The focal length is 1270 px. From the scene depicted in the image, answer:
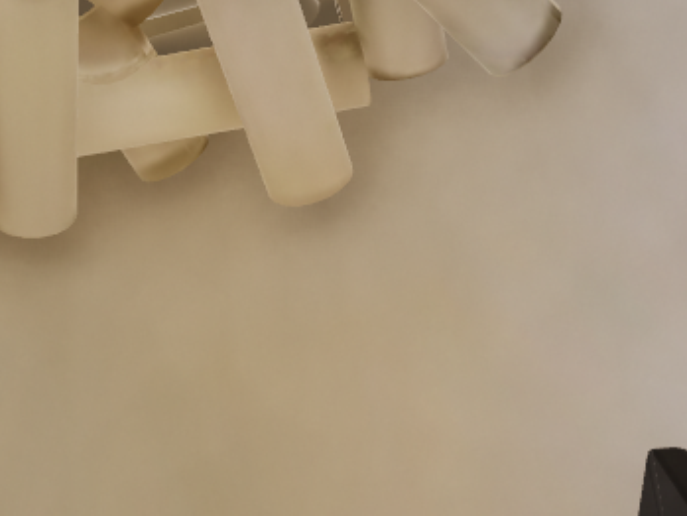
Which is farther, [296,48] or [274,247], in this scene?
[274,247]

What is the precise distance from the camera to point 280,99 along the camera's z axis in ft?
0.74

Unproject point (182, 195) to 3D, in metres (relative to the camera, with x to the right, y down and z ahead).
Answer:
(-0.034, -0.013, 0.262)

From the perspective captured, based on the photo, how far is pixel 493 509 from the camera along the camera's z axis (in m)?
0.19

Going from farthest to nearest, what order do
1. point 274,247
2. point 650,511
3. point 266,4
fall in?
1. point 274,247
2. point 266,4
3. point 650,511

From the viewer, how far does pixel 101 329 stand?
0.23 metres

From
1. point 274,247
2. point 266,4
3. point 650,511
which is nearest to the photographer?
point 650,511

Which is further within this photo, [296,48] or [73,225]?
[73,225]

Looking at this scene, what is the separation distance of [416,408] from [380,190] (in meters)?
0.05

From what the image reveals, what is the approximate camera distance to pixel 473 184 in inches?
9.06

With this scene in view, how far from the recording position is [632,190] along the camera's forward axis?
0.662 ft

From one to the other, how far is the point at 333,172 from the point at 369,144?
20 millimetres

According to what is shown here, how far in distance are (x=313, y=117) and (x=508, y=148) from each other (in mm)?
36

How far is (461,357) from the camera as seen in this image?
20.8cm

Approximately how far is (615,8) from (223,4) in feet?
0.23

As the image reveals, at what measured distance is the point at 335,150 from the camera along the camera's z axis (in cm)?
23.6

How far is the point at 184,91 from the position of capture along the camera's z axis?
24.4cm

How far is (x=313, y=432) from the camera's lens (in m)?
0.21

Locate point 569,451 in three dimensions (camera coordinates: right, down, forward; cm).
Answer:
(3.3, 2.8, 18.5)

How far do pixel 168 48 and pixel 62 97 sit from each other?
0.128ft

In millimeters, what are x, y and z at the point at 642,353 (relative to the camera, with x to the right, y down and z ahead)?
(43, 14, 186)

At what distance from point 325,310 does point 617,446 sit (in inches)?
2.58

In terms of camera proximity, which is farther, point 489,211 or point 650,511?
point 489,211
